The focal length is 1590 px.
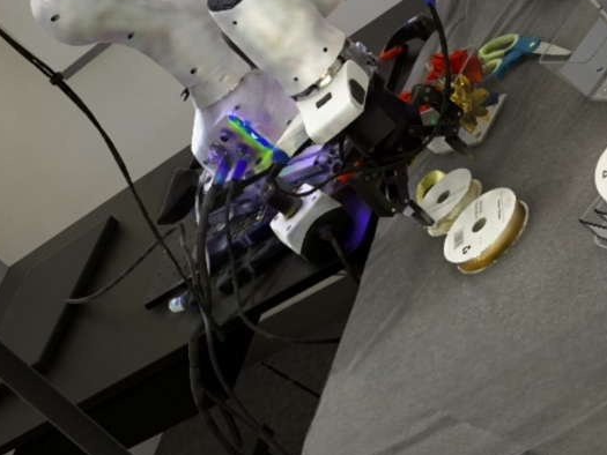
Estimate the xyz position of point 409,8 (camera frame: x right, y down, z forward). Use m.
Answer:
(0.157, -0.323, 2.345)

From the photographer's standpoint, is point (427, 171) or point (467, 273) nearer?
point (467, 273)

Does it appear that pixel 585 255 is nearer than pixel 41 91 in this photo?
Yes

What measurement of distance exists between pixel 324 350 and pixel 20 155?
79.8 centimetres

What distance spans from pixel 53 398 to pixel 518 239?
1.698 feet

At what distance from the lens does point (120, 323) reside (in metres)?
2.381

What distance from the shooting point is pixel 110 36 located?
6.765ft

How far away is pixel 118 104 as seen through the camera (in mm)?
3310

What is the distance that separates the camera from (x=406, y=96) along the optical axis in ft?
6.204

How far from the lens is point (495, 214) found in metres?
1.669

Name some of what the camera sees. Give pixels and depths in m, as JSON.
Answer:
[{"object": "dark grey slab", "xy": [39, 341], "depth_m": 2.543}, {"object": "large white ribbon spool", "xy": [485, 217], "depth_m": 1.683}, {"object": "emergency stop box", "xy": [295, 223], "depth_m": 1.967}]

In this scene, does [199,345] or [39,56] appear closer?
[199,345]

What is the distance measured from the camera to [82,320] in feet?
8.289

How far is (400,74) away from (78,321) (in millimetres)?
702

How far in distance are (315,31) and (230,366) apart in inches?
35.32

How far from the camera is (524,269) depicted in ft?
5.219

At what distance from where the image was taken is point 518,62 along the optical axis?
1.937 m

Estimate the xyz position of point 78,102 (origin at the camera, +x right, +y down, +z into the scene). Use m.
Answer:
(-0.282, -0.157, 1.994)
